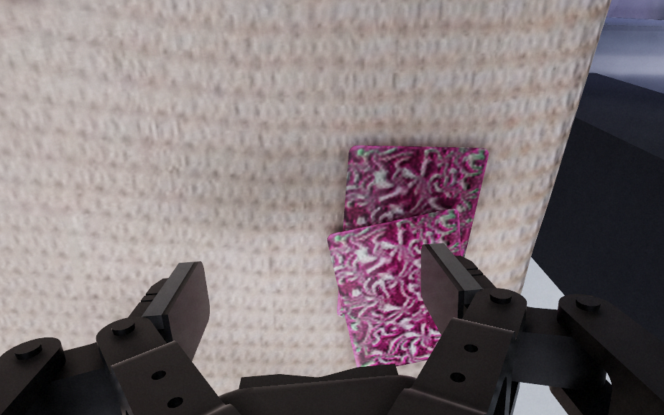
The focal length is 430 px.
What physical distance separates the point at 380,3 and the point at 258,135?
0.06 meters

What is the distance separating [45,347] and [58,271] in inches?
4.10

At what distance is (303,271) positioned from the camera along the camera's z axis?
19.7cm

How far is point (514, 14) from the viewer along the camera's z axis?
0.15 m

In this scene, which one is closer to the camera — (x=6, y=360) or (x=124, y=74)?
(x=6, y=360)

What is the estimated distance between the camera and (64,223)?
0.17 metres

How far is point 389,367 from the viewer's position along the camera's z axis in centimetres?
8.6

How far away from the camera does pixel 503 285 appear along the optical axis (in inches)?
8.29

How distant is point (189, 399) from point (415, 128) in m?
0.13

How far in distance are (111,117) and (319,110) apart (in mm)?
76

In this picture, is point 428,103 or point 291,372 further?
point 291,372

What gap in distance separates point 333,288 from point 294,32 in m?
0.11

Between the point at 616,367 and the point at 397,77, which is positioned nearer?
the point at 616,367

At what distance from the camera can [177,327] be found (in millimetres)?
116

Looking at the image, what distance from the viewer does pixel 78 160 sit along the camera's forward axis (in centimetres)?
16.4

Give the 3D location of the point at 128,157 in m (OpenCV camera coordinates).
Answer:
(-0.078, -0.019, 0.165)

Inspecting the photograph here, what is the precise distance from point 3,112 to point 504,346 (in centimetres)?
17.6

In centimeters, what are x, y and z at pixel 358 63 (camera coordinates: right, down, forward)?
(1.0, -5.2, 15.6)

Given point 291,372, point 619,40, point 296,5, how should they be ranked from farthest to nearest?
1. point 619,40
2. point 291,372
3. point 296,5

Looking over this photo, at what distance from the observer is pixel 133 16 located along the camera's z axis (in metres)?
0.14

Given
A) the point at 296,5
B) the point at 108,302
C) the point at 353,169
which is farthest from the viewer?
the point at 108,302

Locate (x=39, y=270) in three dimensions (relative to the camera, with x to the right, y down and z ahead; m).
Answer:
(-0.125, 0.027, 0.184)

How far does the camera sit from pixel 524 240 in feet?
0.65
